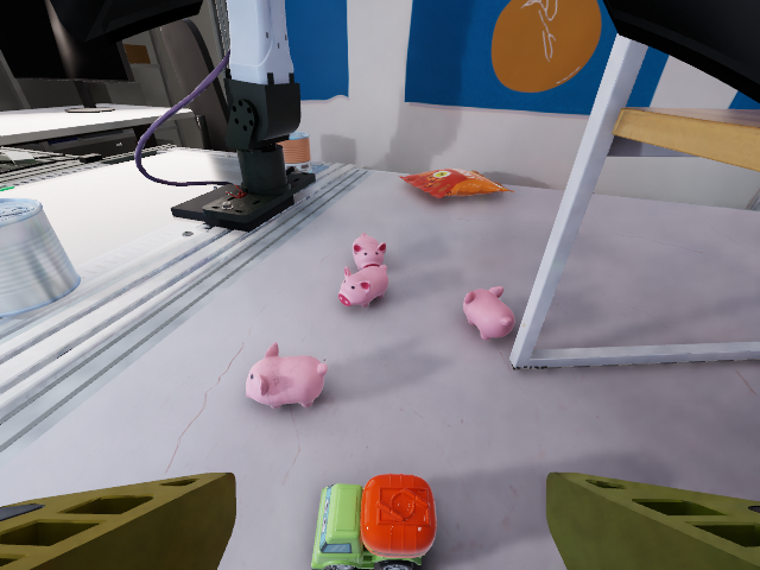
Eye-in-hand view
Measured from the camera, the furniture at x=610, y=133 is 152 millimetres away.
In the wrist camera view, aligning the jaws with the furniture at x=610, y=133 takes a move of 106 millimetres to the right and 118 millimetres up.
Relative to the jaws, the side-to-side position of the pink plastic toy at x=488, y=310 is 82 millimetres to the right.
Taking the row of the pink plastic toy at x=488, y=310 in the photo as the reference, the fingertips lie below it.
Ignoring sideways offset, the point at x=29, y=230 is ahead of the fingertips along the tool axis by 184 millimetres.
